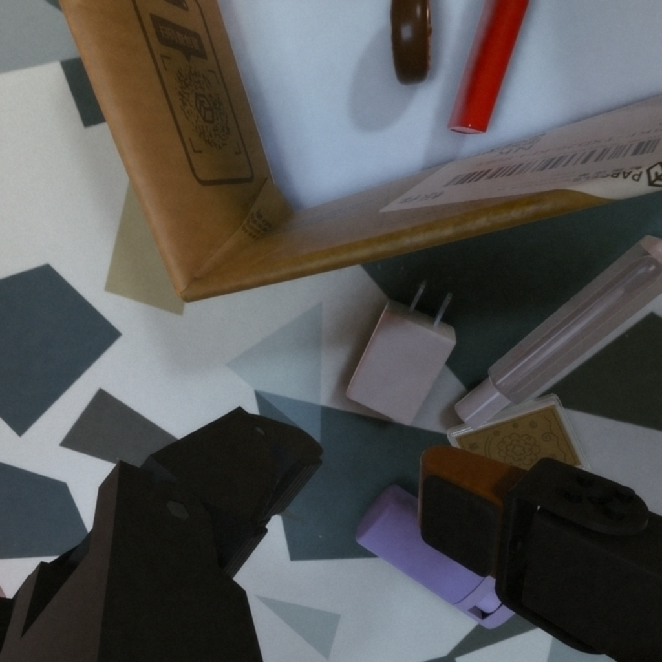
How far away from the viewer does the clear tube seen at [611, 299] sit? (Unit: cm) A rough figure will do. Leave out the unit.
18
camera to the white wall charger seen at [404, 333] distance pls
(Unit: cm) A rough figure will do. Leave out the unit.
20
Is point [297, 455] located more distant from the camera compared to point [227, 545]?
Yes
Can you measure the clear tube seen at [611, 299] to point [258, 466]? (Unit: cm) A rough figure will do. Leave out the unit.
16
Which one's further back, point [324, 236] or point [106, 519]?
point [324, 236]
Tell me how far into the scene point [615, 353] sits, measured from the camera. (Unit: cm) A rough figure will do. Leave out the unit.
20
What's the depth of point [123, 202] in this frame? (Unit: cm) A rough figure will do. Leave out the unit.
23
Range to point [258, 466]? (Unit: cm) A rough figure will do. Leave out the unit.
10
